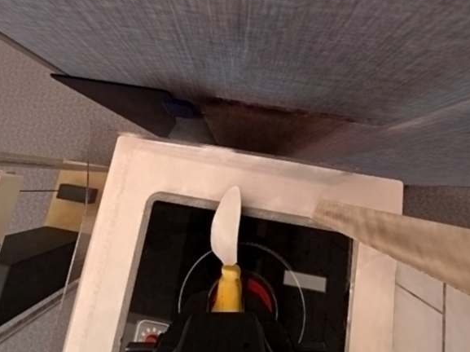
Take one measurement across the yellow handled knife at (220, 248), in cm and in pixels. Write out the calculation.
Real size ≈ 1.9 cm
Edges: (211, 248), (236, 248)
Apparent size = 236 − 211 = 25 px
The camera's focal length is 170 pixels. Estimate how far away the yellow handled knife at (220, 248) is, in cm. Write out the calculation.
Distance from the camera = focal length × real size / apparent size = 170 × 1.9 / 25 = 12.9 cm
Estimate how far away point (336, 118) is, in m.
0.237
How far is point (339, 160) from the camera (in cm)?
49.5
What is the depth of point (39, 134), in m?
0.861
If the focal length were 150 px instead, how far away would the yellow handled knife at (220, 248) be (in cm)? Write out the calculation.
Distance from the camera = focal length × real size / apparent size = 150 × 1.9 / 25 = 11.4 cm
